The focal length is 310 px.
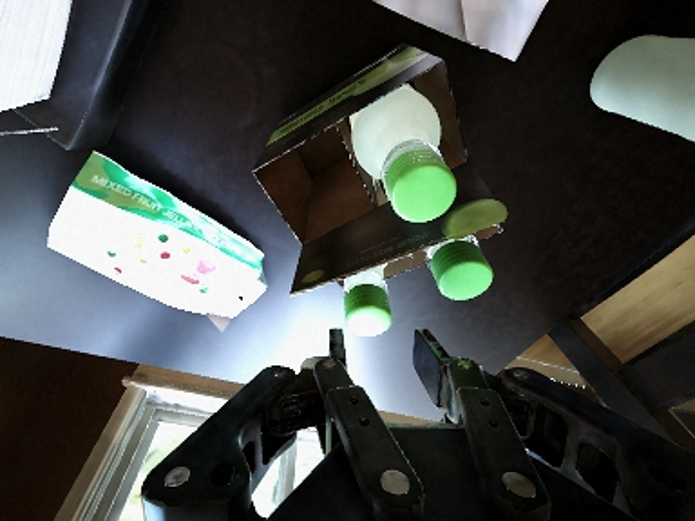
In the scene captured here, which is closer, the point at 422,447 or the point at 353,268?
the point at 422,447

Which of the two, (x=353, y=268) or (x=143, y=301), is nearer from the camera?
(x=353, y=268)

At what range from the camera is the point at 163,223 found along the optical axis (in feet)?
0.981

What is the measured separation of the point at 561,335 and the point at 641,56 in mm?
355

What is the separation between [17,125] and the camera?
0.823 ft

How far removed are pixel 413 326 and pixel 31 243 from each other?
1.527ft

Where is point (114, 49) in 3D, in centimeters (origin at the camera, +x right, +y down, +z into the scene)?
(-15.6, -14.0, 19.7)

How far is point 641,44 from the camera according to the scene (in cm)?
22.4

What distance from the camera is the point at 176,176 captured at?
0.937ft

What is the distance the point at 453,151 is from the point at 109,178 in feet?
0.937

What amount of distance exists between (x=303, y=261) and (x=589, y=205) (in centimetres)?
30.2

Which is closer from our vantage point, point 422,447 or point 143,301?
point 422,447

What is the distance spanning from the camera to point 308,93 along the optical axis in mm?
249

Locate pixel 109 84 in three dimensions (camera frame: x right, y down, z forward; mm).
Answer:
(-173, -127, 214)

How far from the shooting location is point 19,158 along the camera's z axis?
0.878ft

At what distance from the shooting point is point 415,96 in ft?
0.531

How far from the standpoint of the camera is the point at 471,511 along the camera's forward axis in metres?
0.067
